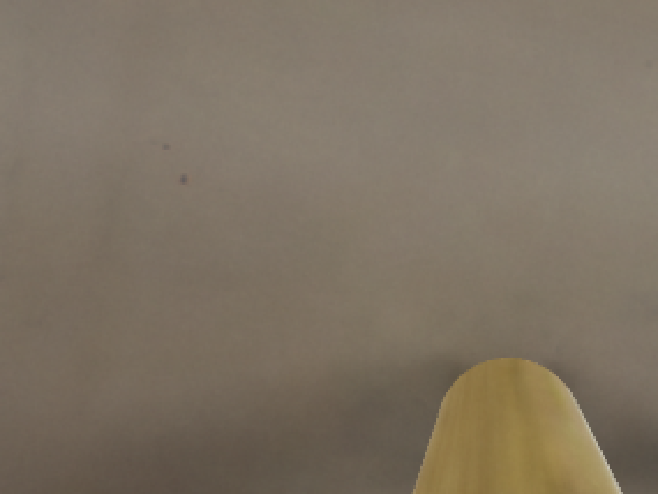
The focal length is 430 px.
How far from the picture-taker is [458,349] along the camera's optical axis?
278 mm

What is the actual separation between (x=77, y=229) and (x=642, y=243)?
360mm

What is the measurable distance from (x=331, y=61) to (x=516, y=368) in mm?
225

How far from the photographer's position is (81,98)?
33.0 centimetres

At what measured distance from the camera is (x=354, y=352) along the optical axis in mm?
297

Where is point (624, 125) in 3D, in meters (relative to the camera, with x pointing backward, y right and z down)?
(-0.240, 0.203, -0.085)

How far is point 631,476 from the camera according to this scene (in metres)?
0.248

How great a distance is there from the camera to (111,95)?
1.071 ft

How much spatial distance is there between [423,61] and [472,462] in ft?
0.804

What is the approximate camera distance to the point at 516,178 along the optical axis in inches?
10.36

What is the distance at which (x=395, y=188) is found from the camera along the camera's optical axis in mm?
286

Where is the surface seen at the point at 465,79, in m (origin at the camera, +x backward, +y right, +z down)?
(-0.271, 0.094, -0.114)

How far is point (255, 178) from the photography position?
310mm

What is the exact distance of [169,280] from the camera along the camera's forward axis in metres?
0.325

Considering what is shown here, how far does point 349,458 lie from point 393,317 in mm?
95

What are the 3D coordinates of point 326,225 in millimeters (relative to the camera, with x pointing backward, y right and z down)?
(-299, 8, -15)
